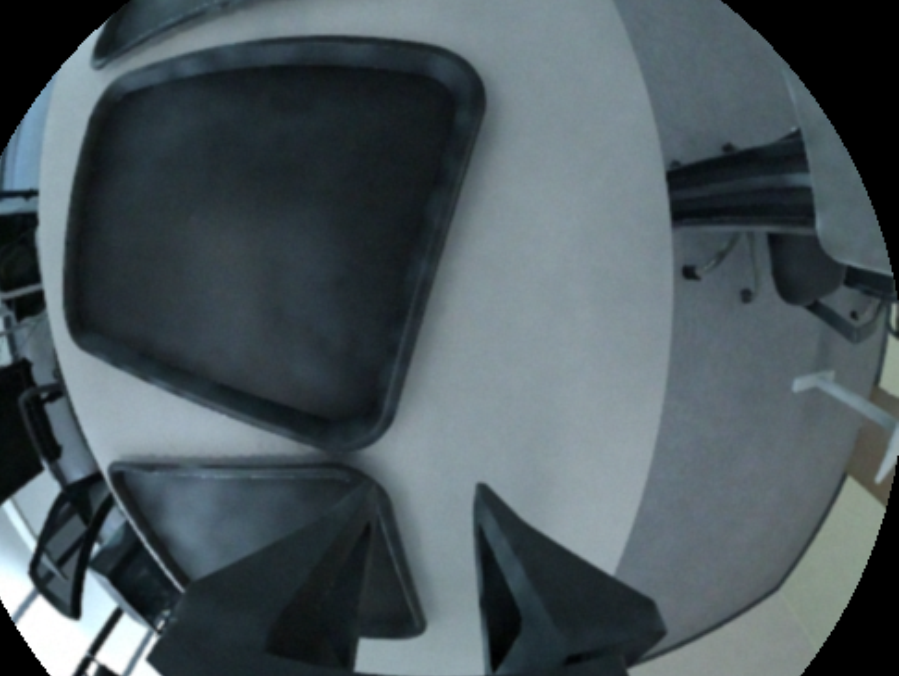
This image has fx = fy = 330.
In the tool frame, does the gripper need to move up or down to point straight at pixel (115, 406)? down
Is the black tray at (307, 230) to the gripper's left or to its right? left
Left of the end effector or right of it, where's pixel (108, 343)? left
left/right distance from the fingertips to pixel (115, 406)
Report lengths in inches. left 14.8 inches
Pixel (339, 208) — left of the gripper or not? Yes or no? yes
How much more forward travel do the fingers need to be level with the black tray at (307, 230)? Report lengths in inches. 5.4 inches
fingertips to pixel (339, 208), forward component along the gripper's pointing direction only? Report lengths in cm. 13.7 centimetres
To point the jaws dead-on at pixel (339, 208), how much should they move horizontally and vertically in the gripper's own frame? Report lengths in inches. left 2.4 inches, then up 4.4 inches
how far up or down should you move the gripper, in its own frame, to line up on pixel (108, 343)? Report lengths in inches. up 1.0 inches
